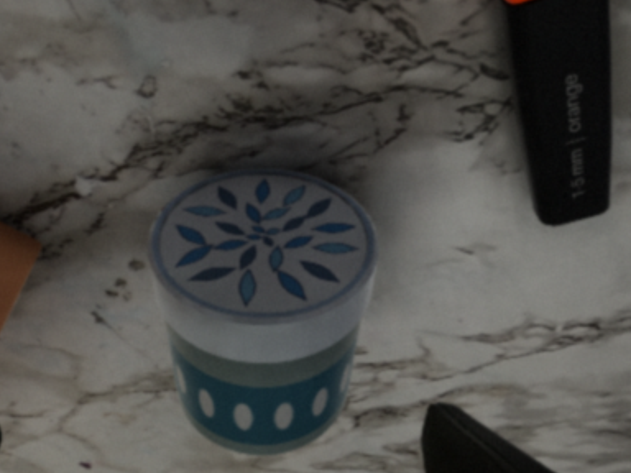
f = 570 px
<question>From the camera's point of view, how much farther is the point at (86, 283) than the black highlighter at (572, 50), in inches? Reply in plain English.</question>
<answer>Close to 2.7 inches.</answer>
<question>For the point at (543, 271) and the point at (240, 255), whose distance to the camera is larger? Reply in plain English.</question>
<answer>The more distant is the point at (543, 271).</answer>
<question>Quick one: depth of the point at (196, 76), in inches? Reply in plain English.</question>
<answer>Its depth is about 6.4 inches.</answer>
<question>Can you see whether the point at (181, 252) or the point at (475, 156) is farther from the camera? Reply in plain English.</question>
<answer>I think the point at (475, 156).</answer>
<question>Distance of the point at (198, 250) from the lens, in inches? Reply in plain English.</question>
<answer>Approximately 6.0 inches.</answer>
